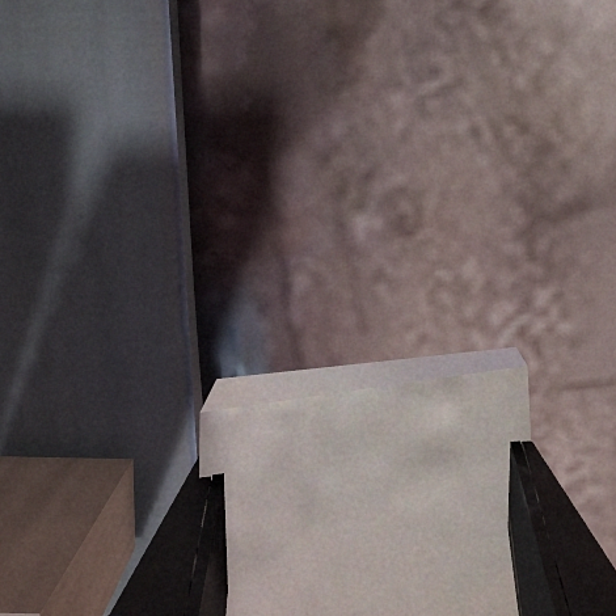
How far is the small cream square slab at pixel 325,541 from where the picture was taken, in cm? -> 11 cm
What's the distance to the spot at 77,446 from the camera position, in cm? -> 25 cm
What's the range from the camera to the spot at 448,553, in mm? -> 109 mm
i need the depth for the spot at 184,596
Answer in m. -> 0.09 m
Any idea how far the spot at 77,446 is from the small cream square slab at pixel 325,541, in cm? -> 16 cm
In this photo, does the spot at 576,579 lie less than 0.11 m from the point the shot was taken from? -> yes
